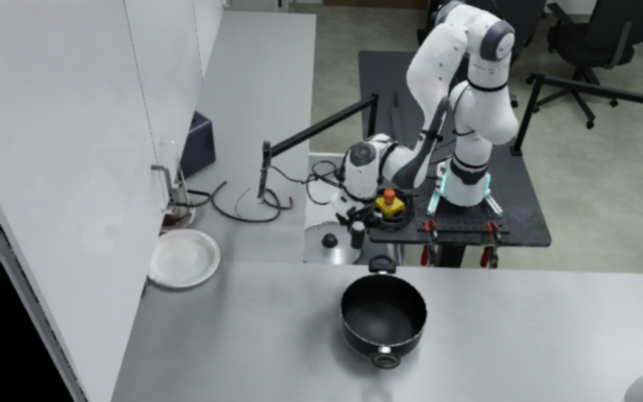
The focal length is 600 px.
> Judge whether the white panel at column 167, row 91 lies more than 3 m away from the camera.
nope
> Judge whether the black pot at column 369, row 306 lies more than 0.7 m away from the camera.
yep
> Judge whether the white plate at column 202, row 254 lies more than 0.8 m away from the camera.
yep
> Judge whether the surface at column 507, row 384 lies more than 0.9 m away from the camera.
yep
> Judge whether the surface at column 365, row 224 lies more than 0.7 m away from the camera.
yep
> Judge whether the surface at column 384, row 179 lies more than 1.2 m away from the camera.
yep
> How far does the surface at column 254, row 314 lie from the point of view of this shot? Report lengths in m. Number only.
1.77
